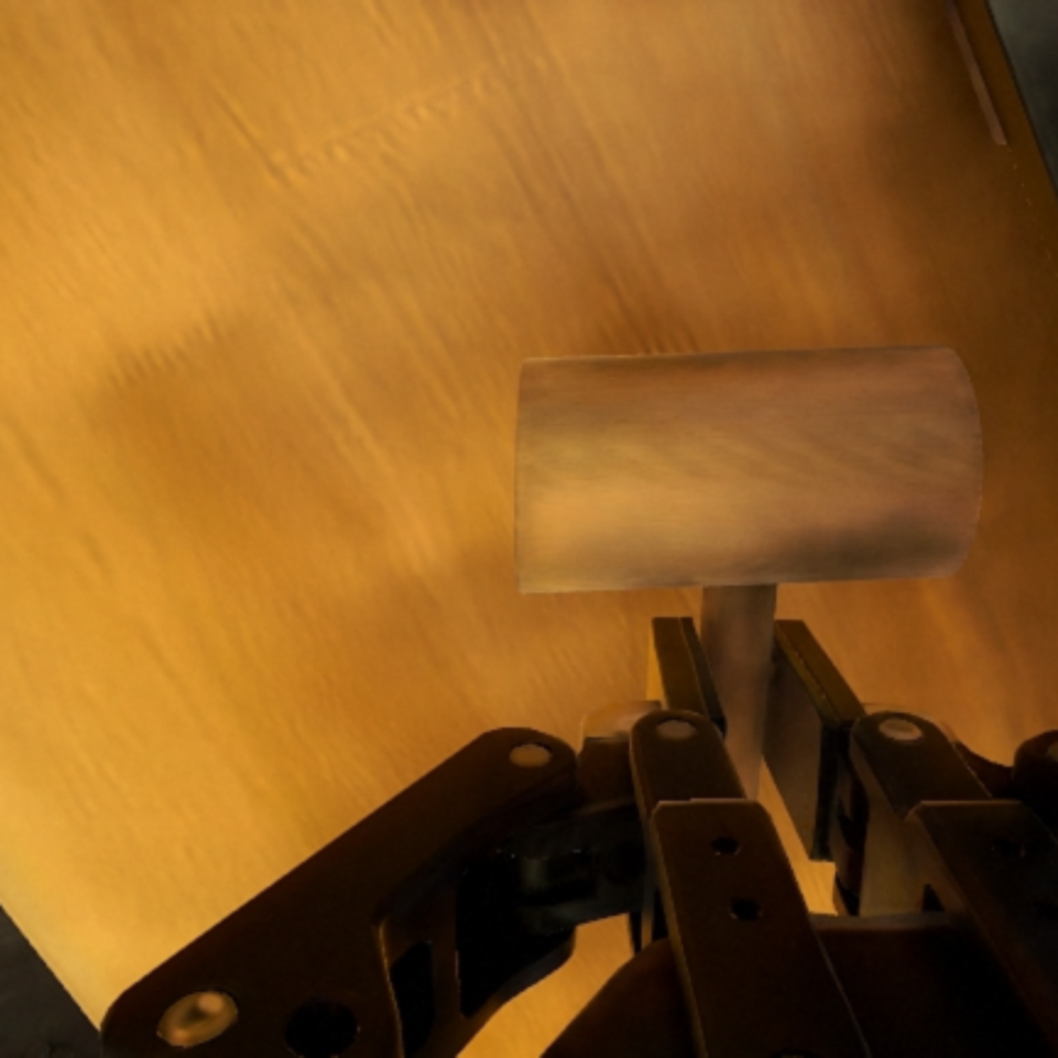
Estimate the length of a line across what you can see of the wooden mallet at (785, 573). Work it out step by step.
True size ≈ 6.2 cm
Edges: (516, 583), (957, 568)
Size in pixels = √((957 - 516)² + (583 - 568)²) = 441 px
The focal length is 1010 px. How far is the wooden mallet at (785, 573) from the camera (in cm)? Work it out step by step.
Depth = focal length × true size / size in pixels = 1010 × 6.2 / 441 = 14.2 cm
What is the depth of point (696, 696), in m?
0.138
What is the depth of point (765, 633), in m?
0.154
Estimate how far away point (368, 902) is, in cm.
9.2
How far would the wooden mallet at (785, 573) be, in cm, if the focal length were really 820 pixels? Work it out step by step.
Depth = focal length × true size / size in pixels = 820 × 6.2 / 441 = 11.5 cm
